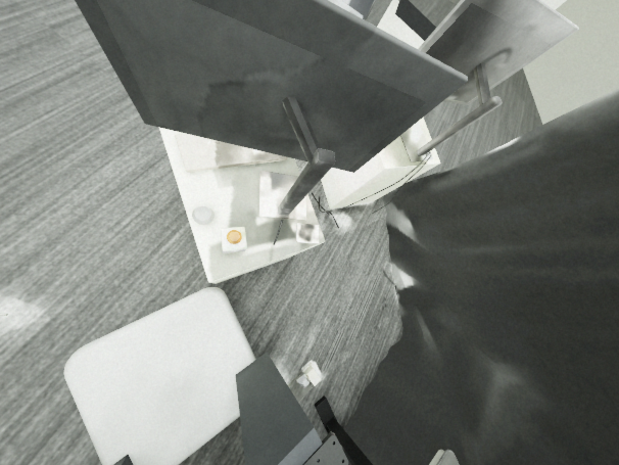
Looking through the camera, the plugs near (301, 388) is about 106.6 centimetres away.
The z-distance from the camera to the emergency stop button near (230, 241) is 56.6 centimetres.
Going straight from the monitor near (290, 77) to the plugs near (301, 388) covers 130.3 centimetres.
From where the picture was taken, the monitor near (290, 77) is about 37.1 centimetres away.
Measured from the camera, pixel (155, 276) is 97.2 centimetres away.
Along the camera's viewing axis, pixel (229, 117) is 45.4 centimetres out.
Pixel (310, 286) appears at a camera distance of 124.2 centimetres.
